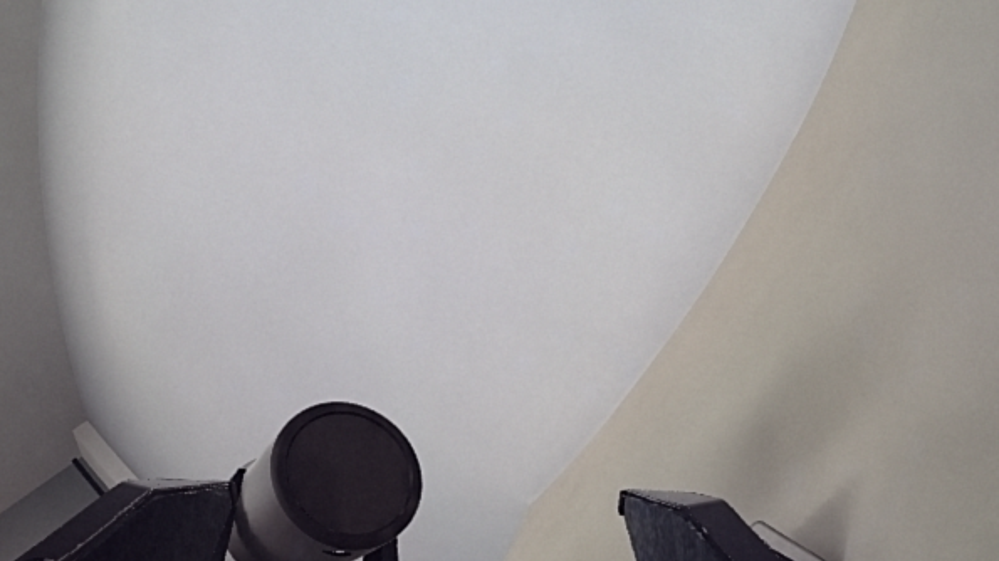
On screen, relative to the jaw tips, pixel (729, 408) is higher.
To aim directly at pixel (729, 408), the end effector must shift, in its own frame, down.
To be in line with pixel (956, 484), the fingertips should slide 19.4 centimeters right.
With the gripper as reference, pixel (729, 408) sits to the right.
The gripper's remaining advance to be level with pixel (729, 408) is 28.1 centimeters.
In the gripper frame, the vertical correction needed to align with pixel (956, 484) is 4.2 centimeters down.
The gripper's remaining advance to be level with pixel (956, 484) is 1.8 centimeters.
